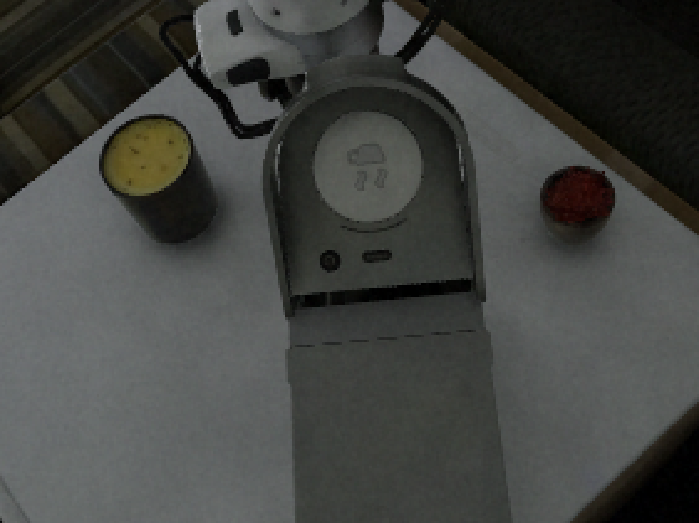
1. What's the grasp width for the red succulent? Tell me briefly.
6.0 cm or so.
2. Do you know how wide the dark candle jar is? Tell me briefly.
Approximately 8.5 cm.
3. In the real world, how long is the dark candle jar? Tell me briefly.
It's about 12.6 cm long.
